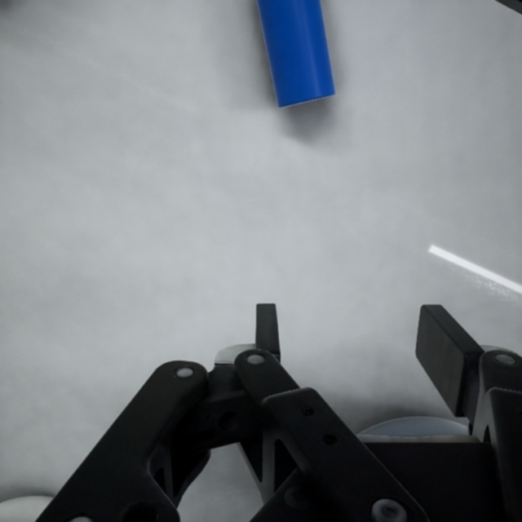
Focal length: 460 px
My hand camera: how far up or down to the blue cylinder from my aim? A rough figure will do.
4 inches up
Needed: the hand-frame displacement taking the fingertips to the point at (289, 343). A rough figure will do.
0 inches to the left, then 2 inches down, then 4 inches forward
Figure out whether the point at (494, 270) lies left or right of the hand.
right
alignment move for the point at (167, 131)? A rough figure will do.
3 inches to the left, then 3 inches up
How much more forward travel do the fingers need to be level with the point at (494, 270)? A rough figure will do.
4 inches
